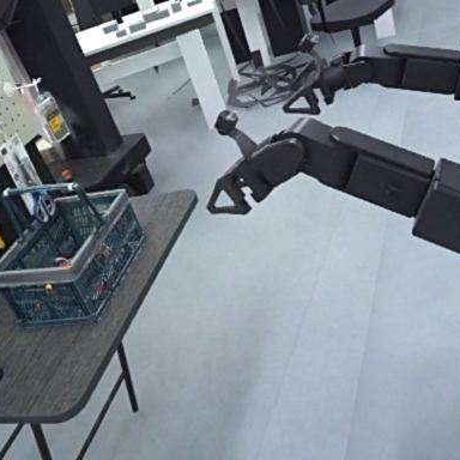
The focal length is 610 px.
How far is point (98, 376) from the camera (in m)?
1.132
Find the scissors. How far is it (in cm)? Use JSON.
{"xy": [16, 149], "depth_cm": 133.7}
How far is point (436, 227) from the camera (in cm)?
79.8
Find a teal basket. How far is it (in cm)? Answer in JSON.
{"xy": [44, 318], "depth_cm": 132.1}
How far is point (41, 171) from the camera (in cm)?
165.0
